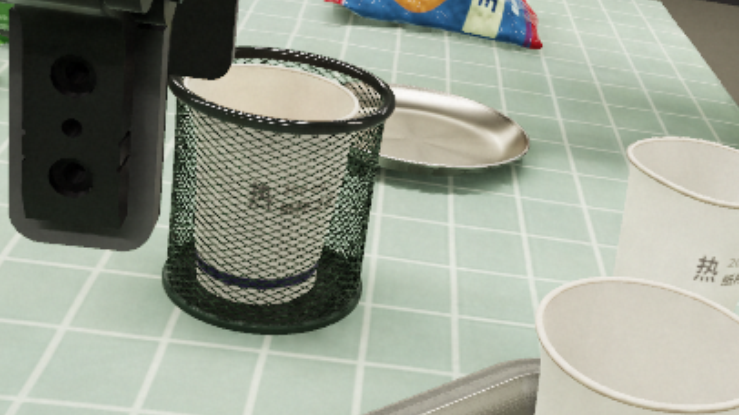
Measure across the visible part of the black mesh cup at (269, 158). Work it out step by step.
Real size ≈ 12.8 cm
Edge pixels: (238, 332), (289, 49)
Size in pixels = √((289 − 238)² + (332 − 49)²) = 288 px
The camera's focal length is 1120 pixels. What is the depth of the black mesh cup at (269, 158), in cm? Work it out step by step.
Distance from the camera = focal length × real size ÷ size in pixels = 1120 × 12.8 ÷ 288 = 49.8 cm
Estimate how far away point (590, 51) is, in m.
0.941
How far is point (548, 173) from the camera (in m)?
0.679
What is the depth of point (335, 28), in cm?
86.9
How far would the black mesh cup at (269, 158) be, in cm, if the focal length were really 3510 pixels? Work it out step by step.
Distance from the camera = focal length × real size ÷ size in pixels = 3510 × 12.8 ÷ 288 = 156.0 cm
